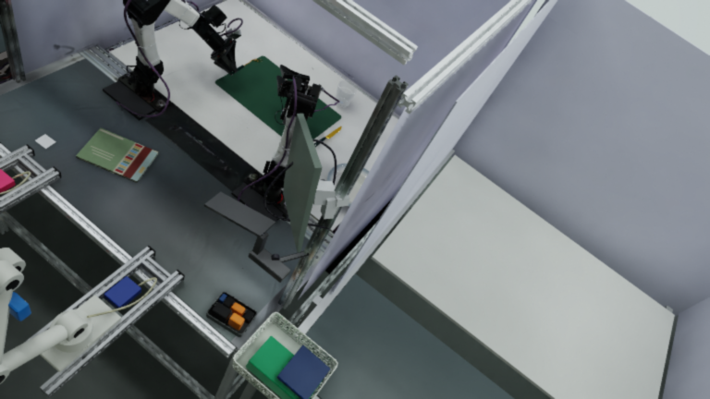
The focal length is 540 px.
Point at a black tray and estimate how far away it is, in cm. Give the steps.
Position in the image: (215, 311)
Edge pixels: (213, 302), (249, 325)
Apparent size = √((249 - 213)² + (325 - 302)²) = 43 px
Actual size ≈ 12.5 cm
Depth = focal length · actual size / apparent size = 540 · 12.5 / 43 = 157.0 cm
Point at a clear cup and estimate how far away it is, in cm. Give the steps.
Position in the image: (343, 92)
Edge pixels: (338, 106), (350, 81)
Apparent size = √((350 - 338)² + (106 - 81)²) = 28 px
Actual size ≈ 11.6 cm
Depth = focal length · actual size / apparent size = 540 · 11.6 / 28 = 223.7 cm
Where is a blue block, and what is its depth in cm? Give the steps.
Position in the image: (299, 368)
Edge pixels: (290, 390), (317, 357)
Apparent size = √((317 - 290)² + (390 - 357)²) = 43 px
Actual size ≈ 12.0 cm
Depth = focal length · actual size / apparent size = 540 · 12.0 / 43 = 150.7 cm
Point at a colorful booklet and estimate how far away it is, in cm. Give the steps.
Position in the image: (123, 164)
Edge pixels: (87, 142), (148, 168)
Apparent size = √((148 - 87)² + (168 - 142)²) = 66 px
Actual size ≈ 21.0 cm
Depth = focal length · actual size / apparent size = 540 · 21.0 / 66 = 171.8 cm
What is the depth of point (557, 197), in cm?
222.7
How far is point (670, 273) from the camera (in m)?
2.148
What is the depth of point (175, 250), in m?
1.655
